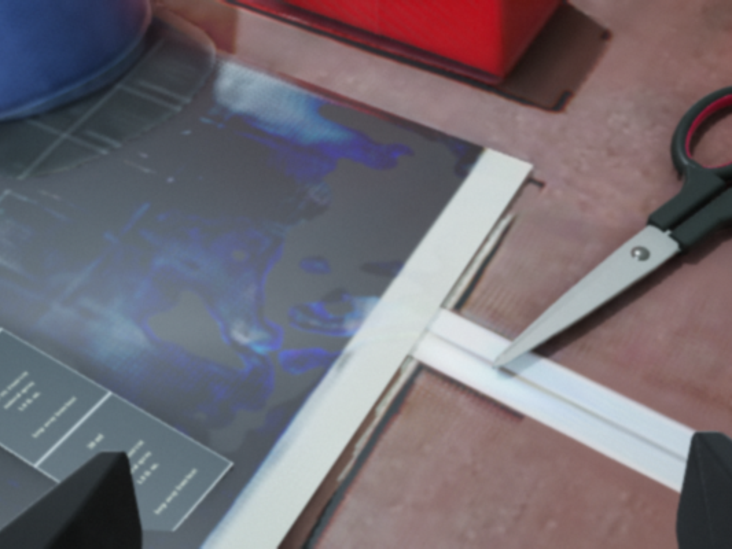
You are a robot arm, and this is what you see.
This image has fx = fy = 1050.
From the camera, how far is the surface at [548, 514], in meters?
around 0.267 meters
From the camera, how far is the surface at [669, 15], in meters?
around 0.390 meters
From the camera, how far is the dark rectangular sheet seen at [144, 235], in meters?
around 0.326 meters
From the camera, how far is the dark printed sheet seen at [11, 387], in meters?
around 0.288 meters
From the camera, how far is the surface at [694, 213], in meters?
around 0.324 meters
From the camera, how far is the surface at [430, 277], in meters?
around 0.313 meters
